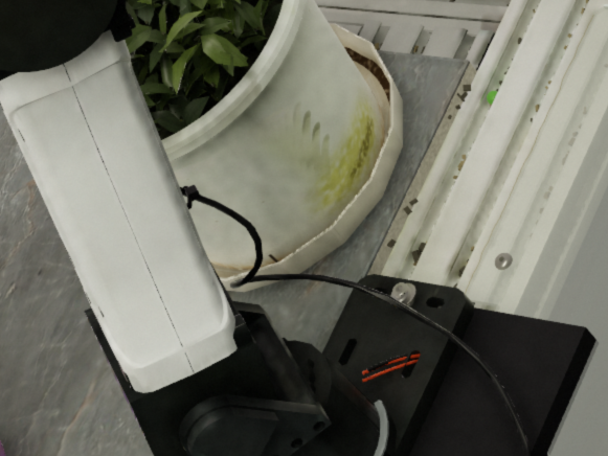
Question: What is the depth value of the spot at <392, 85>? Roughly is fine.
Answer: 1.3 m.

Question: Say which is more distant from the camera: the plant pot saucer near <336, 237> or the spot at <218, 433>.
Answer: The farther one is the plant pot saucer near <336, 237>.

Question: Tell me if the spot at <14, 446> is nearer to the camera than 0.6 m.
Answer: nope

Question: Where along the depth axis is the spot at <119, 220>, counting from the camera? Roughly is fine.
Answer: Estimated at 1.0 m.

